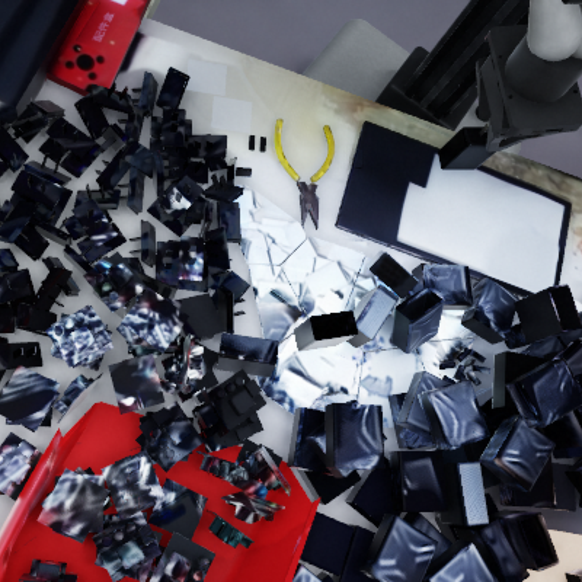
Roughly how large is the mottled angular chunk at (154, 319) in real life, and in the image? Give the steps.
True size ≈ 4.4 cm
Edge pixels: (133, 304), (177, 335)
Apparent size = √((177 − 133)² + (335 − 304)²) = 54 px
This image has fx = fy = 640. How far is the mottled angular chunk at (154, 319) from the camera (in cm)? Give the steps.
Distance = focal length × true size / apparent size = 640 × 4.4 / 54 = 52.1 cm
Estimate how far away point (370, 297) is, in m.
0.600
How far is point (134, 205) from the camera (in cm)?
60.9
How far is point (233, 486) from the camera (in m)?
0.570
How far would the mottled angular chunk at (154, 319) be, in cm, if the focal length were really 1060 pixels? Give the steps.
Distance = focal length × true size / apparent size = 1060 × 4.4 / 54 = 86.4 cm
